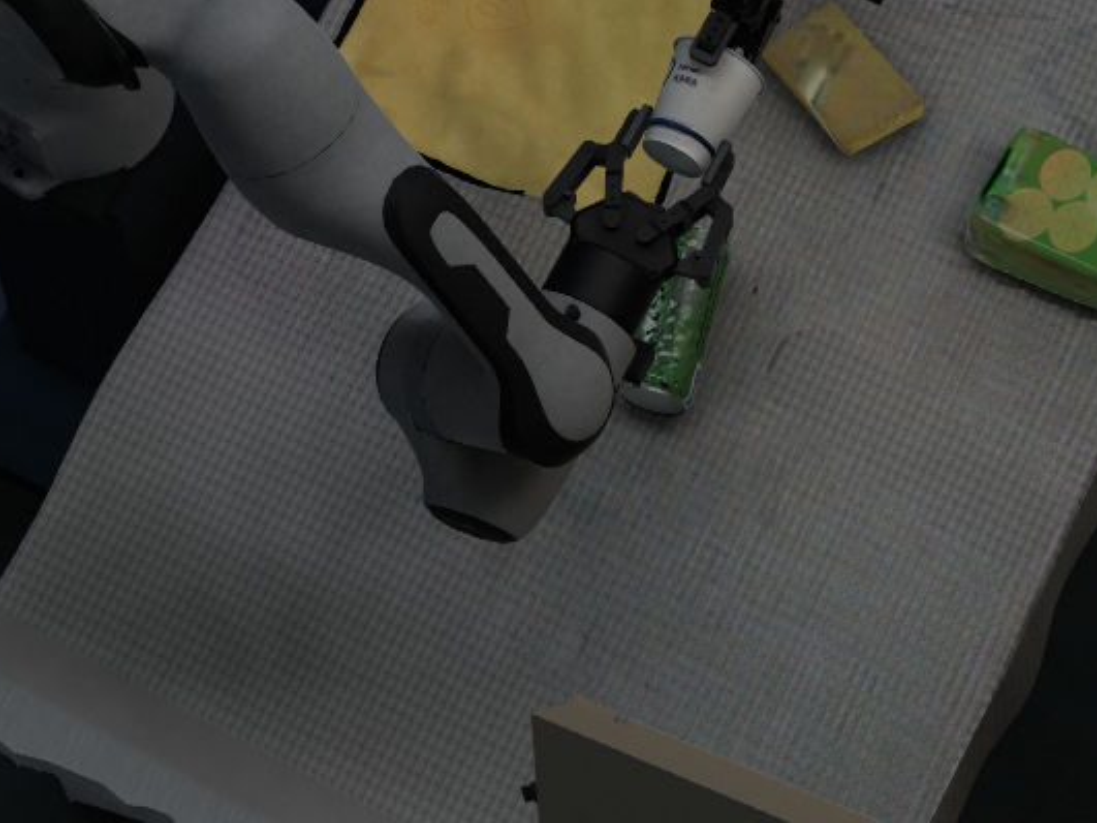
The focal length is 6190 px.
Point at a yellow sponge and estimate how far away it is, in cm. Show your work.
Location: (817, 63)
Edge pixels: (794, 25), (889, 134)
Span in pixels = sqrt((889 - 794)**2 + (134 - 25)**2) = 145 px
Actual span ~ 11.3 cm
Distance = focal length * actual span / span in pixels = 6190 * 11.3 / 145 = 482.4 cm
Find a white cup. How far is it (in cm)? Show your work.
Location: (719, 102)
Edge pixels: (659, 94), (737, 124)
Span in pixels = sqrt((737 - 659)**2 + (124 - 94)**2) = 84 px
Actual span ~ 6.0 cm
Distance = focal length * actual span / span in pixels = 6190 * 6.0 / 84 = 442.1 cm
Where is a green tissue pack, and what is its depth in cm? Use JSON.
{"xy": [1064, 224], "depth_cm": 467.5}
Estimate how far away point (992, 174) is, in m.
4.693
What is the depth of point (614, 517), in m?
4.666
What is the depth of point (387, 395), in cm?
433.2
